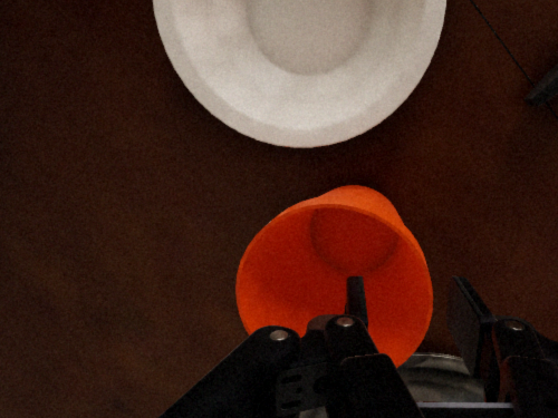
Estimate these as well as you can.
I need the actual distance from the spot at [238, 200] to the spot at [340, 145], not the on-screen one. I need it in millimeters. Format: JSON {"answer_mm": 72}
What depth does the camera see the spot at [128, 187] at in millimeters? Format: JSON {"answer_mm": 278}
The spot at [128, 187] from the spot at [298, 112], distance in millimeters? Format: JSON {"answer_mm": 123}
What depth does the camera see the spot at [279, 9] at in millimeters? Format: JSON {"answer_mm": 222}
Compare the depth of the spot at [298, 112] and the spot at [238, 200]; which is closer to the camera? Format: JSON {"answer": "spot at [298, 112]"}
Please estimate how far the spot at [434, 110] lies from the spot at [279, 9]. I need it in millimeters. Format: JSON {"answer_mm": 99}
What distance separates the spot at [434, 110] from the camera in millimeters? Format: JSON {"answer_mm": 215}
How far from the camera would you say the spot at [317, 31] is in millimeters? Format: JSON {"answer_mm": 219}
